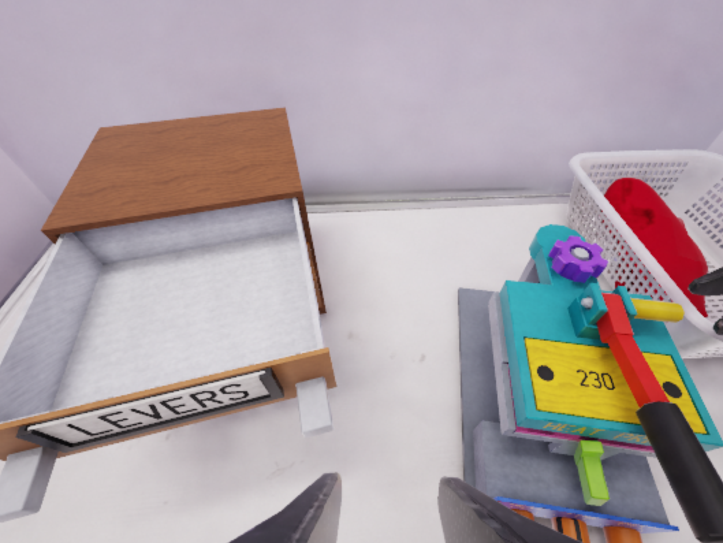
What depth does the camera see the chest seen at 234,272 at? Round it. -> roughly 32 centimetres
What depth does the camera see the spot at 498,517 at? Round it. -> roughly 7 centimetres
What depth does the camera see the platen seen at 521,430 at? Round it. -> roughly 25 centimetres
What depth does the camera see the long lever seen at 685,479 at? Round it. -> roughly 17 centimetres
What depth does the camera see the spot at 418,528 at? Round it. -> roughly 30 centimetres
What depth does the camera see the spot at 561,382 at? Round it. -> roughly 25 centimetres
